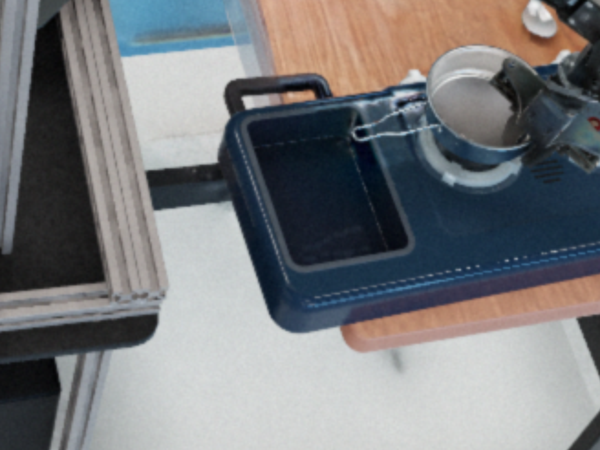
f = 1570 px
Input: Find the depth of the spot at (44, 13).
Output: About 47.2 inches.
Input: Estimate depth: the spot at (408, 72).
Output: About 49.6 inches.
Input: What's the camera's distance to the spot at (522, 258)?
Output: About 46.1 inches.
